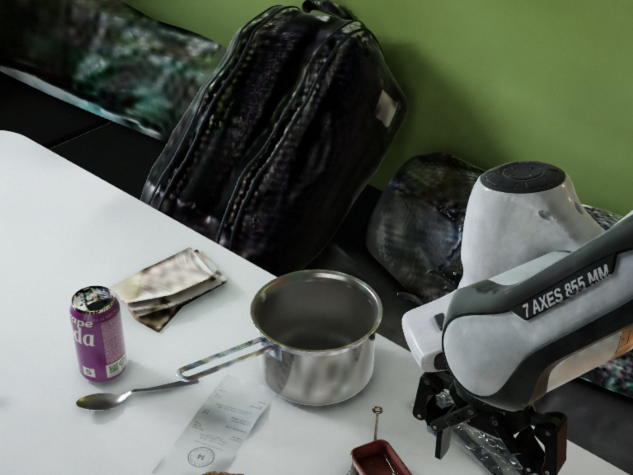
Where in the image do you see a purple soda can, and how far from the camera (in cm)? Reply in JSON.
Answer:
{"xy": [105, 363], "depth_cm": 135.6}

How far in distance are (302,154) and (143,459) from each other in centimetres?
69.5

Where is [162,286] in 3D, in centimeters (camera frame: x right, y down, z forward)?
(-22.7, 7.2, 151.8)

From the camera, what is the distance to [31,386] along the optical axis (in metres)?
1.376

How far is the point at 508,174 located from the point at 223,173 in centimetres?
102.3

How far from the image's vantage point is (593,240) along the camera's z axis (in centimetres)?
65.2

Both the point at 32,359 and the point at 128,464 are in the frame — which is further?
the point at 32,359

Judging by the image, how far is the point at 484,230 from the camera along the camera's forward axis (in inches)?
32.77

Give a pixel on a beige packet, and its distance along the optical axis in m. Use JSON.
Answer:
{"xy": [209, 286], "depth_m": 1.528}

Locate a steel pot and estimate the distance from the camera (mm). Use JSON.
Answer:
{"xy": [325, 351], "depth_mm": 1272}

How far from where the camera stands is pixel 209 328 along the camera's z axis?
4.839 ft

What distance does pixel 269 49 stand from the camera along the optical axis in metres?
1.879

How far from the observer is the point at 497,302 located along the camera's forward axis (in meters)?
0.726

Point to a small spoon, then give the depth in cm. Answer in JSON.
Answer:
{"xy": [107, 404], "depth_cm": 134.5}

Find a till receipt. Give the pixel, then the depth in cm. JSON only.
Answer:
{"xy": [235, 422], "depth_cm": 131.5}

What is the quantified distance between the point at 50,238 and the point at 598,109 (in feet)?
3.077

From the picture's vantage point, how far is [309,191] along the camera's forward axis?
178.3cm

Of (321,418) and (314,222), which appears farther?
(314,222)

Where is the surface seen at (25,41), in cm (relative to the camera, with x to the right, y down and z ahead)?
(-70.5, -47.4, 248.7)

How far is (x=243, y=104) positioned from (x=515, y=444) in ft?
3.386

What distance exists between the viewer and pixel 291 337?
1449 mm

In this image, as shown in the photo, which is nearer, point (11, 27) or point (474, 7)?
point (474, 7)

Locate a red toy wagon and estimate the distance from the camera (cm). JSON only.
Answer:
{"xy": [365, 454], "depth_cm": 122.2}
